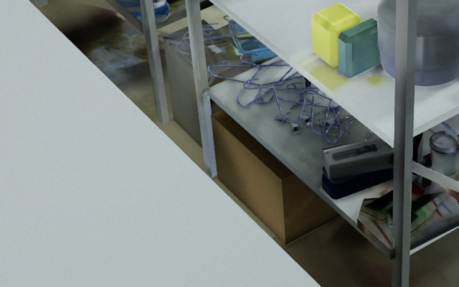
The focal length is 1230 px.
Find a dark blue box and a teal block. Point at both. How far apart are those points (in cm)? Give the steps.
Dark blue box: at (338, 189), depth ≈ 402.3 cm
Teal block: at (365, 43), depth ≈ 370.1 cm
Difference in the image plane ≈ 45.6 cm
Depth difference = 402.3 − 370.1 = 32.2 cm
Straight-line distance = √(difference in the image plane² + depth difference²) = √(45.6² + 32.2²) = 55.8 cm
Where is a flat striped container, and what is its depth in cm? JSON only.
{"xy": [448, 205], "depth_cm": 391.3}
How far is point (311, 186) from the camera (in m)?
4.129
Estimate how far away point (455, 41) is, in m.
3.580
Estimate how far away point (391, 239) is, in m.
3.821
